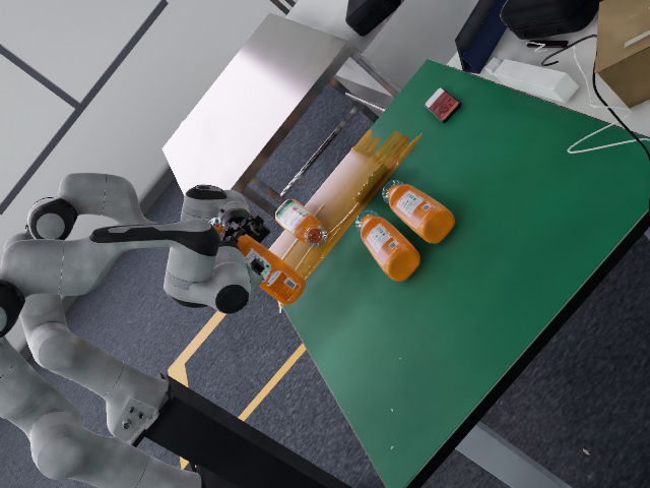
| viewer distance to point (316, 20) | 362 centimeters |
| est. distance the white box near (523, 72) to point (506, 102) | 10 centimeters |
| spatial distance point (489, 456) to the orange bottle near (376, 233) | 59 centimeters |
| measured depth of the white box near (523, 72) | 196 centimeters |
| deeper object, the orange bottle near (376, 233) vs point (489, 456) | the orange bottle near (376, 233) |
